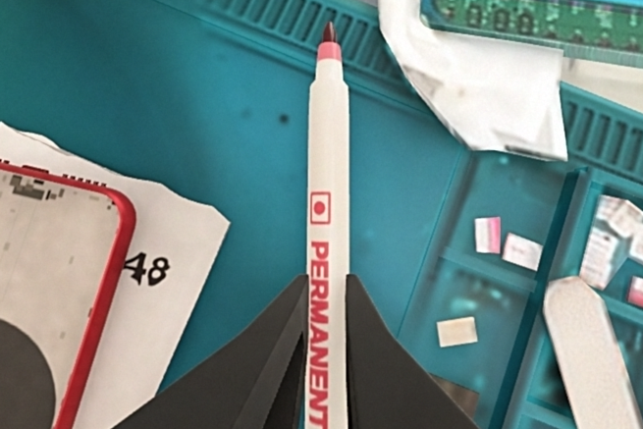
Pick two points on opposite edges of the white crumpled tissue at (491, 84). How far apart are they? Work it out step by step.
Real size ≈ 7.6 cm
Opposite edges: (378, 14), (563, 129)
Apparent size = √((563 − 378)² + (129 − 14)²) = 218 px
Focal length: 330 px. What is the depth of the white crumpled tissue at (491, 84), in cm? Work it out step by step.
Depth = focal length × real size / apparent size = 330 × 7.6 / 218 = 11.5 cm
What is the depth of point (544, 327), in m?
0.10
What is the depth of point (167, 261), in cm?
10.8
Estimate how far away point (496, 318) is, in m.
0.11
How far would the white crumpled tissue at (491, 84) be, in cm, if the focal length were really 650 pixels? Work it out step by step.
Depth = focal length × real size / apparent size = 650 × 7.6 / 218 = 22.7 cm
